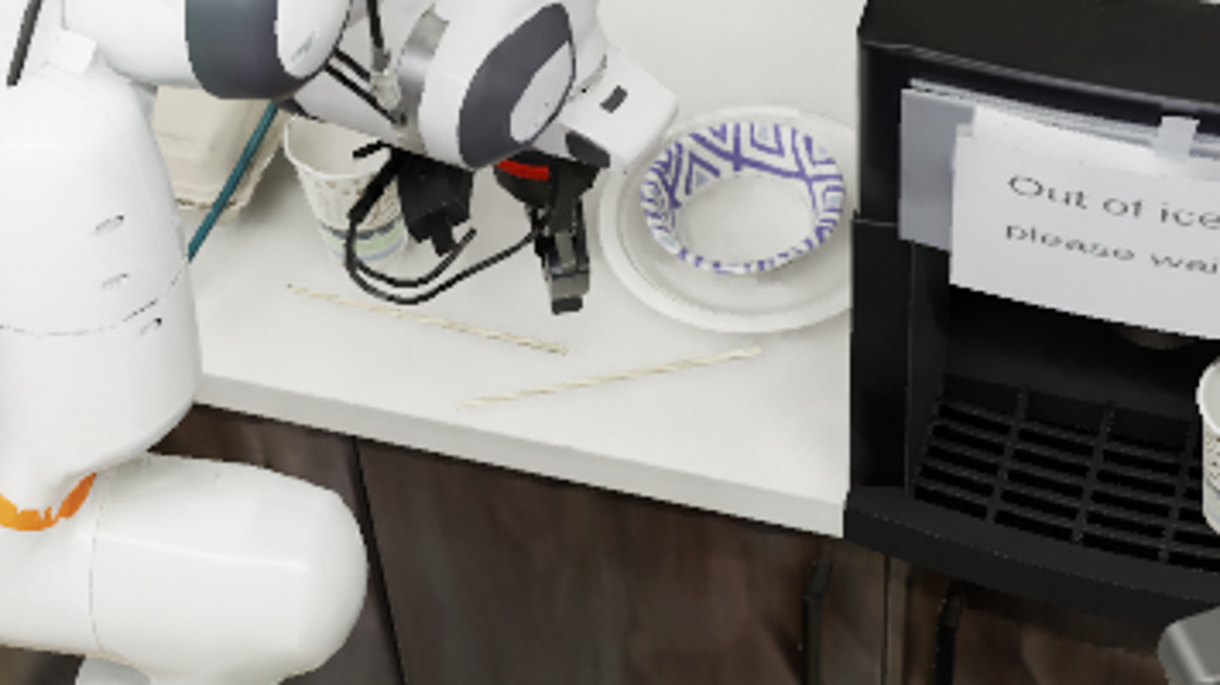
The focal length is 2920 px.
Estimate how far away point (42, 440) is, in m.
1.414
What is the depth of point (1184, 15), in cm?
160.7
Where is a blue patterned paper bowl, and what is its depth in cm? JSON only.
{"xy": [717, 172], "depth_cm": 216.7}
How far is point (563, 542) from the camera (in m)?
2.176
